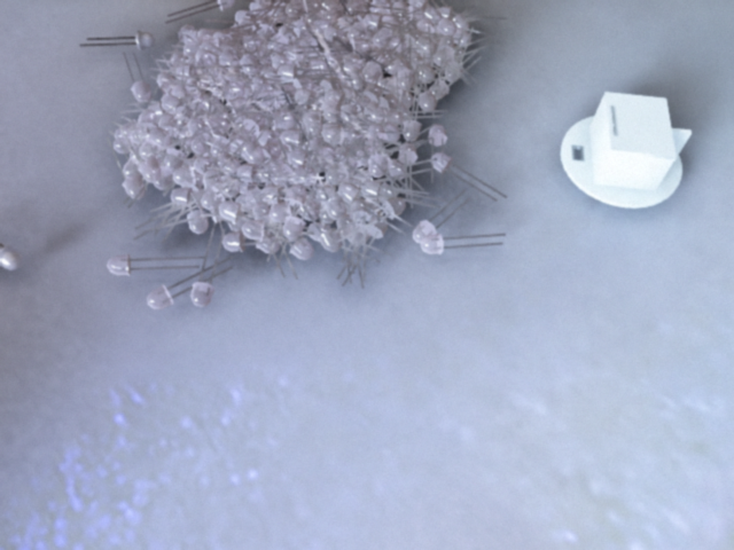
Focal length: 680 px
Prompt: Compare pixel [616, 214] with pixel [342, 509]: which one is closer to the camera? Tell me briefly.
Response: Pixel [342, 509] is in front.

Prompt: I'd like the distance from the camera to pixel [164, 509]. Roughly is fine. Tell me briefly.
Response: Maybe 14 centimeters.

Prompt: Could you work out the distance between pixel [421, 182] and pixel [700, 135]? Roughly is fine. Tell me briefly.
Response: 8 centimeters or so.

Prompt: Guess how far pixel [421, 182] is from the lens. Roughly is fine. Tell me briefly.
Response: I'd estimate 18 centimeters.

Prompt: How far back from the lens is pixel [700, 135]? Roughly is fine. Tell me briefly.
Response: The camera is 19 centimeters from pixel [700, 135].

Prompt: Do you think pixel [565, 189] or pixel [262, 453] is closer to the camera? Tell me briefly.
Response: Pixel [262, 453] is closest.

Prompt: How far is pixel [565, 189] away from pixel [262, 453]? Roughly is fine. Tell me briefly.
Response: Straight line: 10 centimeters.

